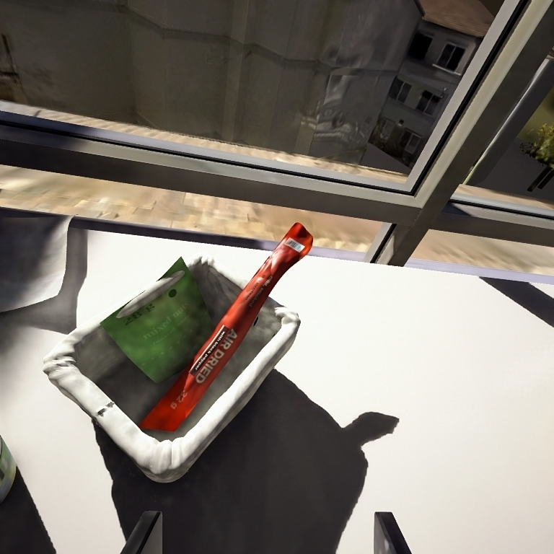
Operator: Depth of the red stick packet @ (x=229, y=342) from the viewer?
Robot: Roughly 312 millimetres.
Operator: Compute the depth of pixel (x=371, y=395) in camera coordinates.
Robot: Roughly 378 millimetres.
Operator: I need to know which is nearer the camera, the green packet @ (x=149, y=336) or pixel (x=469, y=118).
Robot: The green packet @ (x=149, y=336).
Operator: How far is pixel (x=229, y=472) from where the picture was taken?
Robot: Roughly 290 millimetres.
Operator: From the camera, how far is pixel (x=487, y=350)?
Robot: Roughly 473 millimetres.
